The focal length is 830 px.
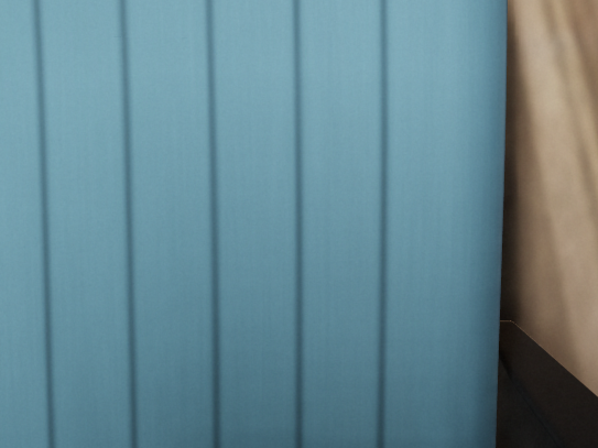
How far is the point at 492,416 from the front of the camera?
90mm

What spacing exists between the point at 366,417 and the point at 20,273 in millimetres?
38

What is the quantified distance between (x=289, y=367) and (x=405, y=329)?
0.012m

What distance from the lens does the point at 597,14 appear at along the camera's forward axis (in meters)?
0.125

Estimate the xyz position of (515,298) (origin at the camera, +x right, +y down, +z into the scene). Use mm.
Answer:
(34, 12, 130)

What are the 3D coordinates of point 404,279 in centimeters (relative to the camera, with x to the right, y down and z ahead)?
(1.1, 0.6, 8.4)

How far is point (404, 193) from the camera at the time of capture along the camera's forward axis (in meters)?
0.083

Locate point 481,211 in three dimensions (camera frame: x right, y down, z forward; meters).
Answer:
(0.018, -0.001, 0.084)

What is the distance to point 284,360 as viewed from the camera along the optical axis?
0.277 ft

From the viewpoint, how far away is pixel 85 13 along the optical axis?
0.259 ft

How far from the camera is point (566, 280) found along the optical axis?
13.0 cm

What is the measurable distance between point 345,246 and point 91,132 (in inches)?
1.08

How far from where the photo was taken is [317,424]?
0.086 m

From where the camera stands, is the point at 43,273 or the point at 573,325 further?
the point at 573,325

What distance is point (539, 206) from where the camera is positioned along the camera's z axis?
0.128 metres

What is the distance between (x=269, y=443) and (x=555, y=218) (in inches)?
2.55

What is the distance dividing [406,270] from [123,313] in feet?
0.094

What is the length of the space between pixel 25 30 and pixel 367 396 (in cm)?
5.0

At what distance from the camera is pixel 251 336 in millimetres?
84

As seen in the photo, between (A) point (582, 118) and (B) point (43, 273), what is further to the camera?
(A) point (582, 118)

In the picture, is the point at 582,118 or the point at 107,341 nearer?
the point at 107,341
